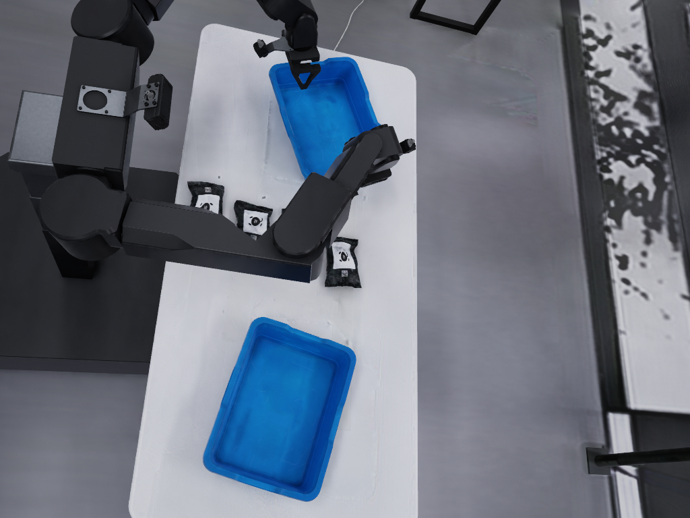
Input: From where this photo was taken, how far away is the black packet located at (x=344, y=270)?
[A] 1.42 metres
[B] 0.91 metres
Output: A
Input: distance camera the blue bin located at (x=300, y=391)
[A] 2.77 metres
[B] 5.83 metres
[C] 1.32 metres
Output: C
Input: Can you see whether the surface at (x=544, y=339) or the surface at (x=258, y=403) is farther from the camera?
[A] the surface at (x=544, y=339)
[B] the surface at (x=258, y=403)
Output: A
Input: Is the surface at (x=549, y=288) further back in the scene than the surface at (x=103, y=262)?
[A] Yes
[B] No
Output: A
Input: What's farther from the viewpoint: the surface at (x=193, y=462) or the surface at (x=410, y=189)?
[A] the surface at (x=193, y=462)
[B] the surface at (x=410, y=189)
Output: B
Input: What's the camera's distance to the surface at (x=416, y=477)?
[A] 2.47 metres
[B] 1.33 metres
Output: B
